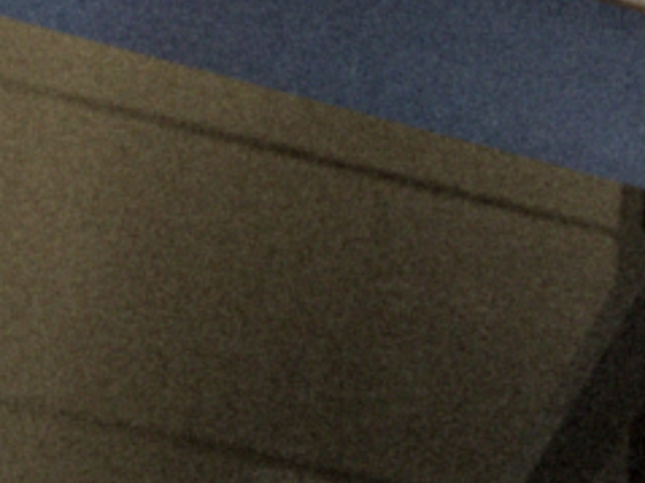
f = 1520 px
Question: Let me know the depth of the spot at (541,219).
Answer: About 1.347 metres

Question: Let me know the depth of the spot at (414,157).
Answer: About 1.364 metres

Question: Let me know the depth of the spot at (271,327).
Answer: About 1.234 metres

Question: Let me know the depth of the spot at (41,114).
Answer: About 1.321 metres

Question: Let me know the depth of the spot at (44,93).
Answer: About 1.335 metres

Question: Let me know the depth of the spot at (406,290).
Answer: About 1.278 metres

